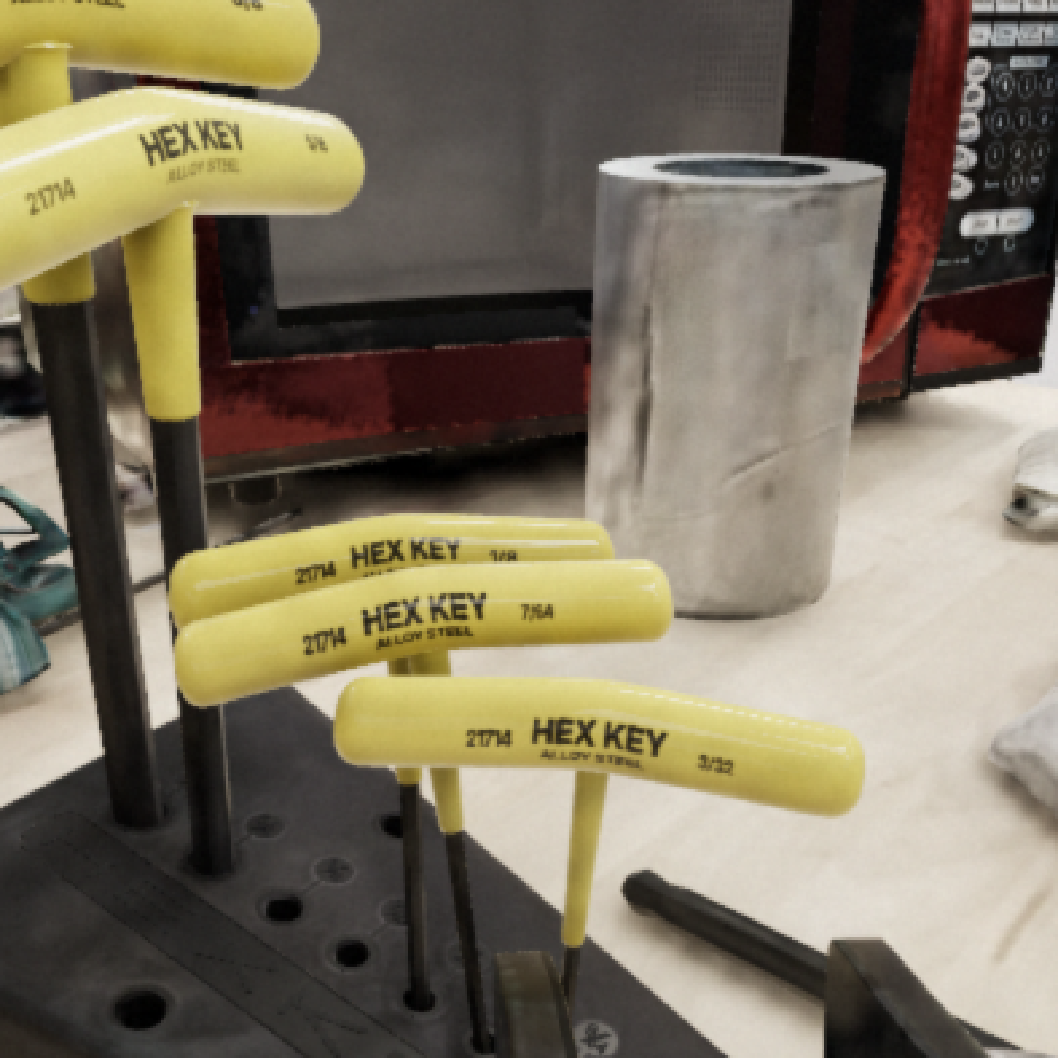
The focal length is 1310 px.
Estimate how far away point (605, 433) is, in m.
0.486
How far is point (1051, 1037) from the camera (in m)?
0.292
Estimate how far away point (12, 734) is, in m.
0.415
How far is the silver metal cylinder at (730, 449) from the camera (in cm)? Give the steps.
Physical span ≈ 17.6 cm
Endpoints: (724, 619), (742, 153)
Span in pixels = √((742 − 724)² + (619 − 153)²) = 466 px
Distance = focal length × physical span ÷ span in pixels = 1310 × 17.6 ÷ 466 = 49.5 cm
